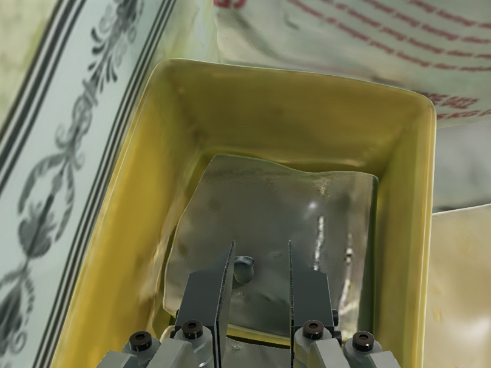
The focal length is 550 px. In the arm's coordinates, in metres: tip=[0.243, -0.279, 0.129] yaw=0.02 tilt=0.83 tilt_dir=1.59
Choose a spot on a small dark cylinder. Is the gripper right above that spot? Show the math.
Small dark cylinder: at (240, 269)
Spot straight below the gripper: (268, 297)
Gap right in the picture ≈ -0.014 m
Gap up in the picture ≈ 0.011 m
Picture right, in the arm's axes = (cos(yaw), sin(yaw)) = (cos(0.02), sin(0.02)) = (1.000, 0.020)
Picture up, in the arm's axes = (-sin(yaw), cos(yaw)) = (-0.020, 1.000)
Move = gap right × picture right + gap up × picture up = -0.014 × (1.000, 0.020) + 0.011 × (-0.020, 1.000) = (-0.014, 0.011) m
Target = tip + move = (0.243, -0.279) + (-0.014, 0.011) = (0.229, -0.268) m
Distance to move = √((-0.014)² + 0.011²) = 0.018 m
Lined up (within 0.02 m)? 0.018 < 0.02, so yes
